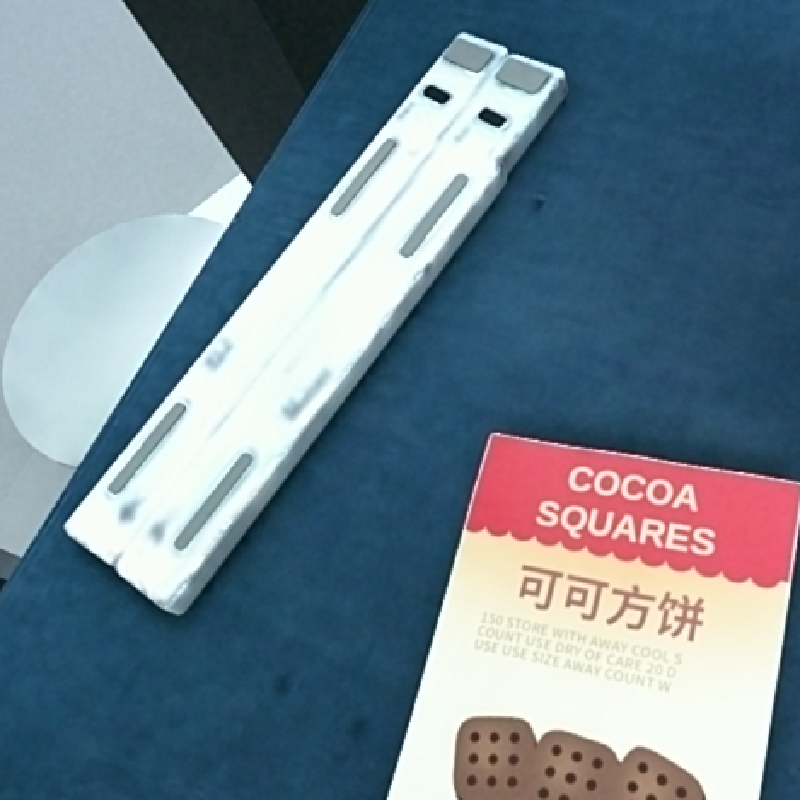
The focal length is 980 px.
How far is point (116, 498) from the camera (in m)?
0.375
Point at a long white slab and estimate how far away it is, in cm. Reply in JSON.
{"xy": [258, 413], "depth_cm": 37.8}
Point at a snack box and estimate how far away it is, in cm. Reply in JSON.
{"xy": [630, 618], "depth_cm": 28.4}
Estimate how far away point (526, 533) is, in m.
0.301
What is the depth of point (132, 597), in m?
0.374
